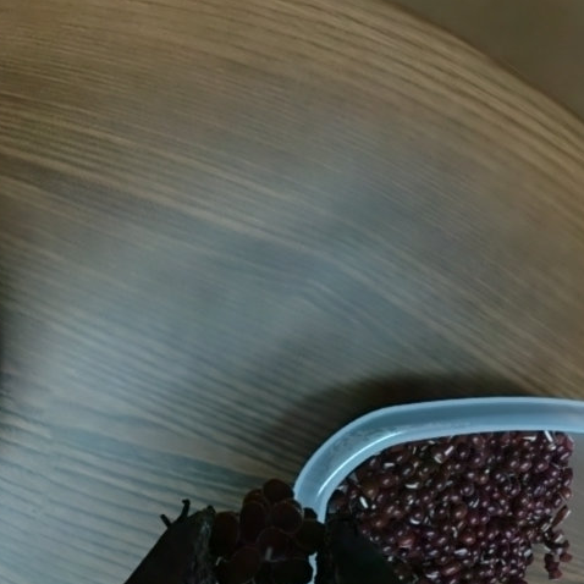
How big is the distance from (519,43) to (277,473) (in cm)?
25.9

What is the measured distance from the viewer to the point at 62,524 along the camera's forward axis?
0.664 ft

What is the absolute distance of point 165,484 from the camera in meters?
0.209

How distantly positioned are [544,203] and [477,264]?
5.8cm

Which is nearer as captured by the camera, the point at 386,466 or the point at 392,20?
the point at 386,466

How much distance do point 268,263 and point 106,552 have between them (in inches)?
6.66

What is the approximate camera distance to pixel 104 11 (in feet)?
0.706

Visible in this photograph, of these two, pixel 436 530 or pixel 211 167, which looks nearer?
pixel 436 530

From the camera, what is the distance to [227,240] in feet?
0.710

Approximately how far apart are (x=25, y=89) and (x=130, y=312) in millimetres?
137

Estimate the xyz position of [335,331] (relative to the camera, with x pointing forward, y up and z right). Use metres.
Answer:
(0.219, -0.018, 0.020)

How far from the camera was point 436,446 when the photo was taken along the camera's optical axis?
18.3 centimetres

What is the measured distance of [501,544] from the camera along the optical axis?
18.1cm

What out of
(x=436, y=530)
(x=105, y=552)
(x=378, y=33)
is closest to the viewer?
(x=436, y=530)

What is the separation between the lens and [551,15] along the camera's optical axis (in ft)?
0.596

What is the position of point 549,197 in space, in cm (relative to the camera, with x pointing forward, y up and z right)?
(23.4, 5.8, 14.0)

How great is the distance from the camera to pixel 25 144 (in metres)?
0.209

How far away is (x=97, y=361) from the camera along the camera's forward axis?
8.21 inches

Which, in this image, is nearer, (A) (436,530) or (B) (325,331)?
(A) (436,530)

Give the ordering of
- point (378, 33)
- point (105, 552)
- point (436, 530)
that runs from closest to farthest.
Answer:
1. point (436, 530)
2. point (105, 552)
3. point (378, 33)

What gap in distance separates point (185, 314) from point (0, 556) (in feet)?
0.573

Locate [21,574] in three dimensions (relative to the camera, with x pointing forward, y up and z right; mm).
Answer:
(198, -151, -153)

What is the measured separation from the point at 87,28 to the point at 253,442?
0.235m
